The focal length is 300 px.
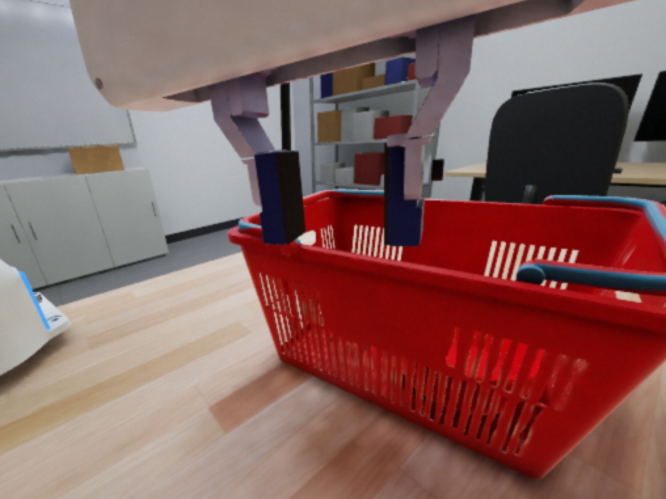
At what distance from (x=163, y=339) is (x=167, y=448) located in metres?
0.158

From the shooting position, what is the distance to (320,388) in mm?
274

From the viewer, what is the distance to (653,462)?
232 millimetres

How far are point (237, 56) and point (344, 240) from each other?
1.052 ft

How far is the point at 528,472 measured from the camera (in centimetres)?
21.1

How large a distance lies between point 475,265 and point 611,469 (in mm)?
184

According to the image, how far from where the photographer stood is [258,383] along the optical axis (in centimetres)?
27.4

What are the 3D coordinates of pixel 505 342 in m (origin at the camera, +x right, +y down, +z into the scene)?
(0.159, 0.096, 0.317)

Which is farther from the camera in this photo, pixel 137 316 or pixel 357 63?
pixel 137 316

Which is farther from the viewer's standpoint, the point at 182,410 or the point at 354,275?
the point at 182,410

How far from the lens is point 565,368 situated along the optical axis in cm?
17.0

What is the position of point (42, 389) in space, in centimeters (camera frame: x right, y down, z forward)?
(-30.0, 14.5, 24.4)

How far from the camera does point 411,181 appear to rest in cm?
10.5

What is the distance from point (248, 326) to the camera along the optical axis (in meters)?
0.364

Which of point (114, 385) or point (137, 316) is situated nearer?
point (114, 385)

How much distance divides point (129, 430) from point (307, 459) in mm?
154

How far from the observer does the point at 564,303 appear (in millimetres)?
149

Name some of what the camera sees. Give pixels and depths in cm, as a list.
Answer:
- red basket (378, 295): 20.5 cm
